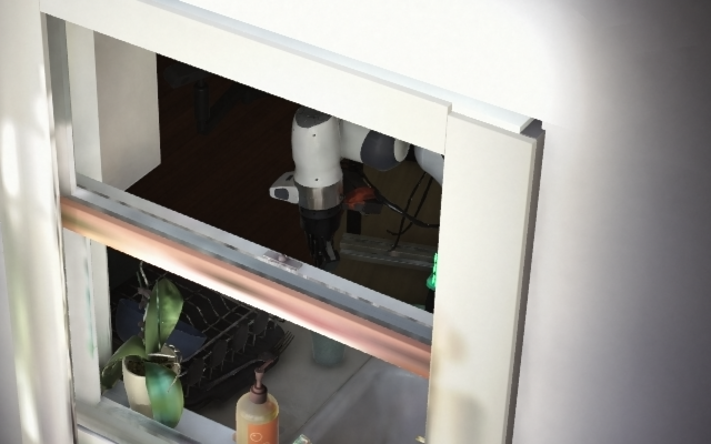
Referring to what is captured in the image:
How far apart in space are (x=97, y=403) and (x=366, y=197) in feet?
2.271

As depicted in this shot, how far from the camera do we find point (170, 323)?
106.21 inches

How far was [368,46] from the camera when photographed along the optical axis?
1996mm

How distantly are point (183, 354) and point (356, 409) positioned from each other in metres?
0.338

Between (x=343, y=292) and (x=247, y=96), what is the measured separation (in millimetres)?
1223

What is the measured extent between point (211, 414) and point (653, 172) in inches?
58.54

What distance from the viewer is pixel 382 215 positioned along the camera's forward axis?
3.850 metres

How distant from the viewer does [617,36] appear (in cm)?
181.2

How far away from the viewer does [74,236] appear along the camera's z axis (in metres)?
2.540

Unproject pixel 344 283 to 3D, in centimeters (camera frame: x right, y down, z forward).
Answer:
(-1.4, 8.0, 230.8)

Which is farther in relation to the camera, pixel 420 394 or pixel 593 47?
pixel 420 394

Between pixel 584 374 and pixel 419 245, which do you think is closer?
pixel 584 374

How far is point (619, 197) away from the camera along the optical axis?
1.910m

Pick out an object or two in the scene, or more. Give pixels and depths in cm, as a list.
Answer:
- potted orchid (154, 387): 267.1 cm

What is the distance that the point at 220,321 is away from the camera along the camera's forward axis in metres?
3.369

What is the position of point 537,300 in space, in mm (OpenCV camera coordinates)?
(210, 91, 2046)

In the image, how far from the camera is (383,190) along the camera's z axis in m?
3.931

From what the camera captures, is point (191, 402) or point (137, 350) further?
point (191, 402)
